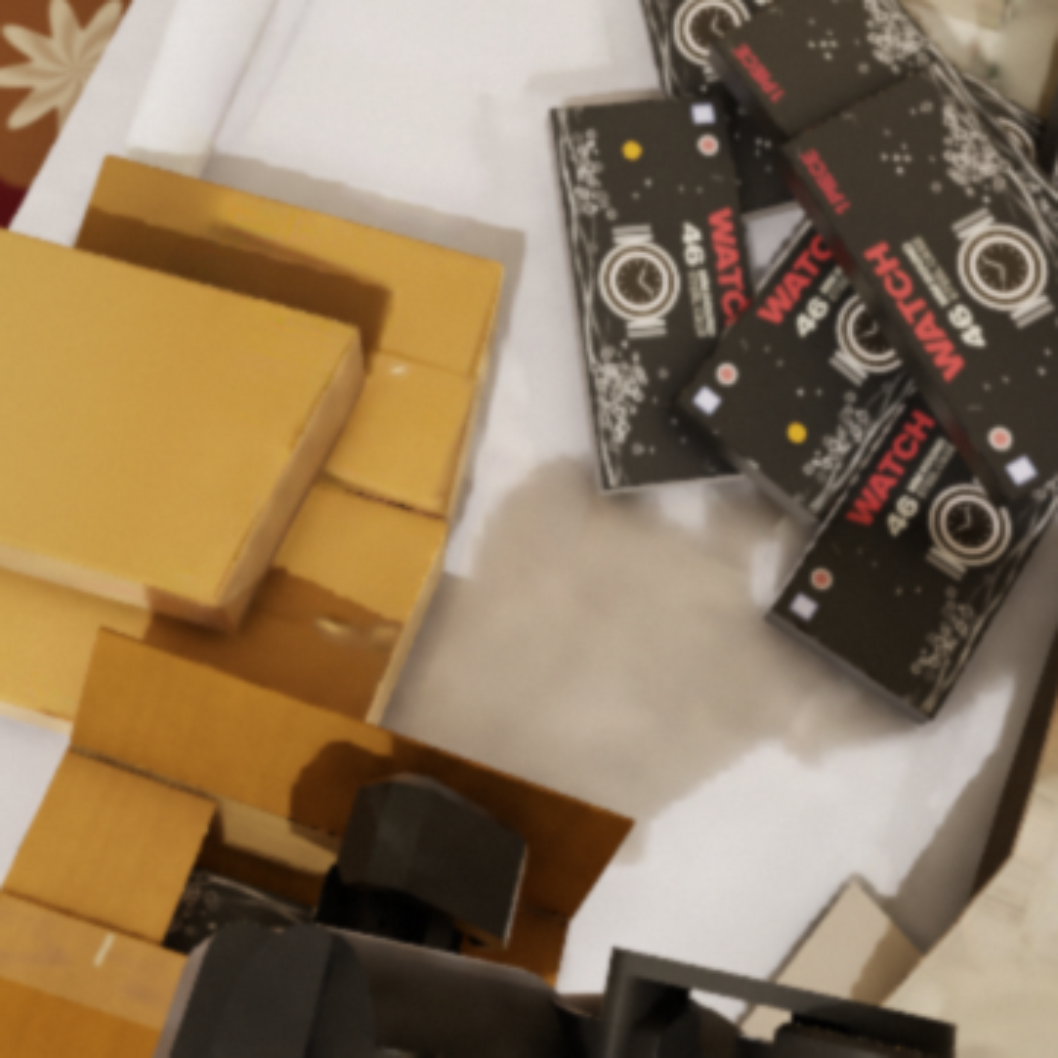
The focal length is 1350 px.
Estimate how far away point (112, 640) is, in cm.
44.6
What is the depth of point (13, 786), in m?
0.559
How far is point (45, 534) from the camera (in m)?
0.482
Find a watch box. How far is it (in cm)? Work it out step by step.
Location: (904, 150)
Endpoints: (885, 336), (1054, 227)
Apparent size = √((1054 − 885)² + (336 − 227)²) = 201 px
Real size ≈ 8.5 cm
Depth = focal length × real size / apparent size = 1350 × 8.5 / 201 = 57.1 cm
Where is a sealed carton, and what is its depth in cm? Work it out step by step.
Location: (203, 446)
Endpoints: (52, 580), (143, 267)
Apparent size = √((143 − 52)² + (580 − 267)²) = 326 px
Real size ≈ 12.3 cm
Depth = focal length × real size / apparent size = 1350 × 12.3 / 326 = 50.9 cm
